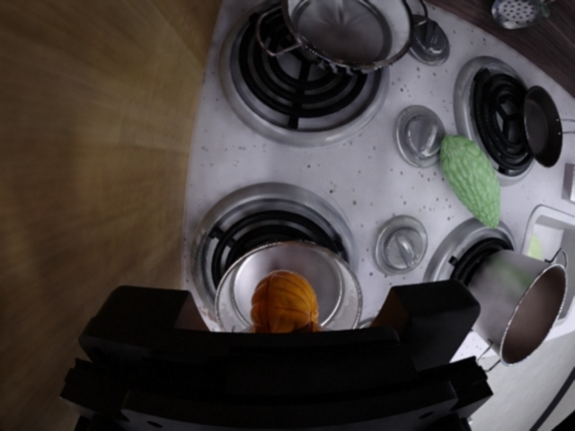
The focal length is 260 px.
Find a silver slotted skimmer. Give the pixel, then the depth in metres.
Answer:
[505,24], 0.127 metres

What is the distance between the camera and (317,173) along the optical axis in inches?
7.42

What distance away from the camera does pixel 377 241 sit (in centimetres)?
19.4

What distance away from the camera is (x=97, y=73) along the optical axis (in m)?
0.064

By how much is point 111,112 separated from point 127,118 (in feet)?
0.039

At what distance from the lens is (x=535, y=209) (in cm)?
20.0

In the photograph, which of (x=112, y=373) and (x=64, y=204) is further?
(x=64, y=204)

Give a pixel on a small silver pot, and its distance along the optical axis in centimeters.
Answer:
(358, 36), 15.2 centimeters

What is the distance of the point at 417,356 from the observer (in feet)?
0.159

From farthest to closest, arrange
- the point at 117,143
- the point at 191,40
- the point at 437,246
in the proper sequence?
the point at 437,246
the point at 191,40
the point at 117,143

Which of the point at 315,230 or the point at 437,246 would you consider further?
the point at 437,246

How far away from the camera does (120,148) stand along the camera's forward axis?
0.301 ft

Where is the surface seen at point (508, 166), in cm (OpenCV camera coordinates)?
(19.8, -4.4, 17.5)

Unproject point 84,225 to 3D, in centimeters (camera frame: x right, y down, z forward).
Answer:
(-7.2, 0.4, 7.5)

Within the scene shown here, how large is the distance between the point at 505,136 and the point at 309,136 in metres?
0.188

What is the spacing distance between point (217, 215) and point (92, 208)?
0.104m

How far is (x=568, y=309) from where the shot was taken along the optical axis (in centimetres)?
24.0

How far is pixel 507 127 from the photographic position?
176 mm

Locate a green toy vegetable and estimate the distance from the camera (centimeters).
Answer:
(464, 165), 15.6 centimeters

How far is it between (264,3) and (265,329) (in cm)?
22.2
